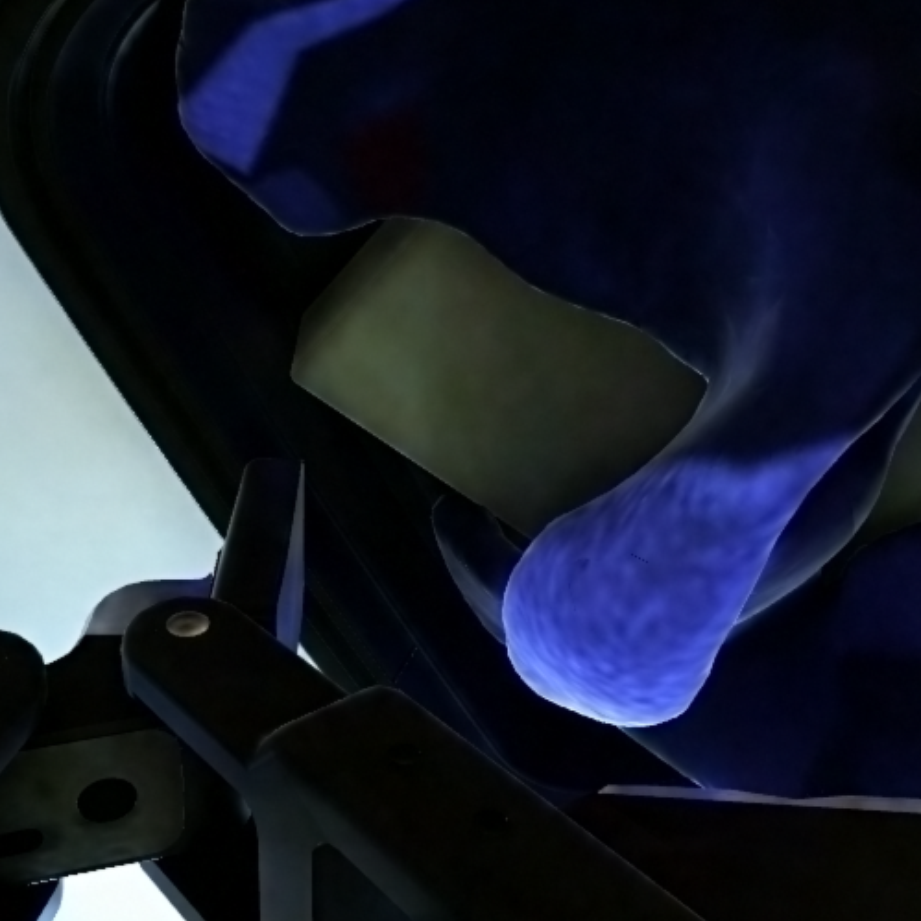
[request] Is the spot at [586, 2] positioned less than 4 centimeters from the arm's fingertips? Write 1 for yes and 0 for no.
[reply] 0
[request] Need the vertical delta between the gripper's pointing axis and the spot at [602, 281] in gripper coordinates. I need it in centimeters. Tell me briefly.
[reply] The spot at [602, 281] is 2.2 centimeters up.
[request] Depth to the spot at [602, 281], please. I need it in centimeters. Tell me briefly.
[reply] Around 18.4 centimeters.
